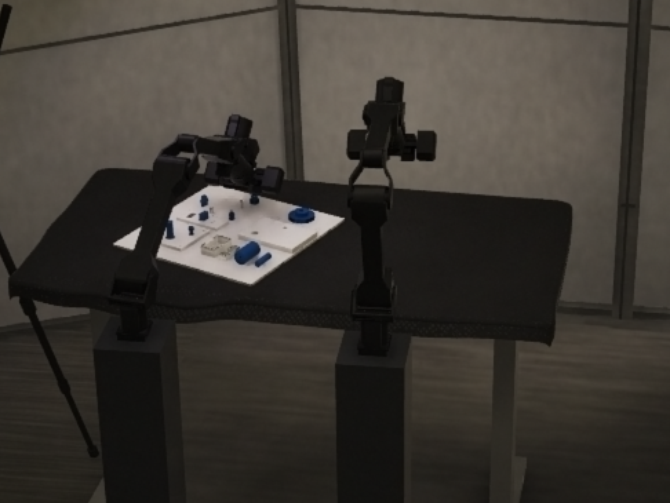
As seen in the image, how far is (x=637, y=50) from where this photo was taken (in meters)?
4.725

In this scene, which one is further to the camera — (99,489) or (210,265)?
(99,489)

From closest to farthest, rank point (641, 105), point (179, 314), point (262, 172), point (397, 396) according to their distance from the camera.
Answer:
point (397, 396) < point (179, 314) < point (262, 172) < point (641, 105)

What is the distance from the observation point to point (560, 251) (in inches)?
156.36

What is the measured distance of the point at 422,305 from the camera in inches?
148.03

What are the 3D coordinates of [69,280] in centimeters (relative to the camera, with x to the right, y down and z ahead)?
(-58.3, 6.4, 388.8)

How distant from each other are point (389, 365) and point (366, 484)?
28.8 cm

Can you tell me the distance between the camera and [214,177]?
4.124m

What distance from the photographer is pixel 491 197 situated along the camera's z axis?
4232 millimetres

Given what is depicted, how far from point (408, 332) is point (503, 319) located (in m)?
0.201

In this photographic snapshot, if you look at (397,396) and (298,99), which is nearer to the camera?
(397,396)

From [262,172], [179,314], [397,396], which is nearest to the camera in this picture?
[397,396]

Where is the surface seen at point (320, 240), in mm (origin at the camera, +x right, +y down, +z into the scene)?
(-33, -25, 4043)

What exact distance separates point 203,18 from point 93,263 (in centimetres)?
110.0

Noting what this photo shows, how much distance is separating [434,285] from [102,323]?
0.877 m

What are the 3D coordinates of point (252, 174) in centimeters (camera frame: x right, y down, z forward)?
(-19.0, -17.9, 409.9)

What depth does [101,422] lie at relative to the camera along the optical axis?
3695 mm

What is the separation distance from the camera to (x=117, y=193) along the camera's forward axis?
4287mm

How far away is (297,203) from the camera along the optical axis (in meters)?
4.224

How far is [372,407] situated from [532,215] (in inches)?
31.14

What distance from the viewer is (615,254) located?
5100 mm

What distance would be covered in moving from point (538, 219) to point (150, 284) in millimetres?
1004

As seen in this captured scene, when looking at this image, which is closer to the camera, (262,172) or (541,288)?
(541,288)
